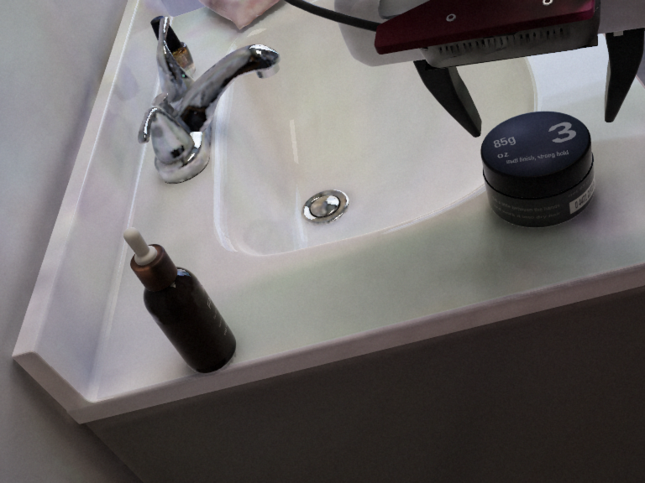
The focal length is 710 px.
distance from the spot at (304, 450) to the faucet handle at (176, 147) is roughly 11.5 inches
Measured from the camera, the farther of the faucet handle at (176, 147) and the brown dropper bottle at (180, 301) is the faucet handle.
The photo places the sink drain stopper at (328, 205) at a depth of 30.4 inches.
The distance from the brown dropper bottle at (180, 301) to the sink drain stopper at (328, 205) is 14.2 inches.
In this photo, of the black round jar at (569, 199) and the spot at (331, 425), the more distant one is the spot at (331, 425).
The spot at (64, 100) is at a depth of 24.8 inches.
From the viewpoint of this photo, the spot at (3, 380) is 17.5 inches away.
